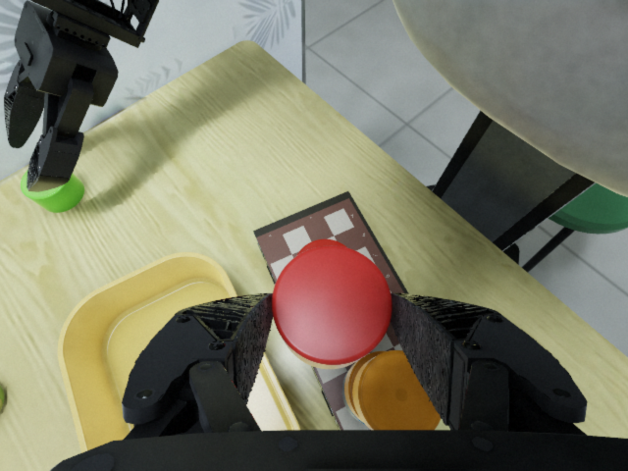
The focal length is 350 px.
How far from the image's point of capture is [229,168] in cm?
47.0

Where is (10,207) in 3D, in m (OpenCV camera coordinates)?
(-0.381, -0.035, 0.443)

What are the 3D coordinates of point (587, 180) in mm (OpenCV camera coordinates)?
(288, -58, 375)

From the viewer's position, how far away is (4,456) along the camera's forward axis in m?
0.335

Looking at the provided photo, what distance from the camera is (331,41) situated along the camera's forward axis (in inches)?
64.44

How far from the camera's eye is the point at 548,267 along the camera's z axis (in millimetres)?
1203

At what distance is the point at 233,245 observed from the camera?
425 mm

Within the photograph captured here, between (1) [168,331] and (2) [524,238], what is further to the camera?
(2) [524,238]

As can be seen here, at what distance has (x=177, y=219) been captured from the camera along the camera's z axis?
1.439 feet

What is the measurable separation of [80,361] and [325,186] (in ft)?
1.058

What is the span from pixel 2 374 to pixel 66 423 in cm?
9.0

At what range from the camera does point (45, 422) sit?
347mm

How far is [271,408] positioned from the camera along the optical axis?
0.352m

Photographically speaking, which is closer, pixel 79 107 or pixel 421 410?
pixel 421 410

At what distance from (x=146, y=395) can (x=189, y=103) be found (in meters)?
0.515

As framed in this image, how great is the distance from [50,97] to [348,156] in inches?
12.96

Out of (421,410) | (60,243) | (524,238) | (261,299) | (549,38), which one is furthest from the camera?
(524,238)
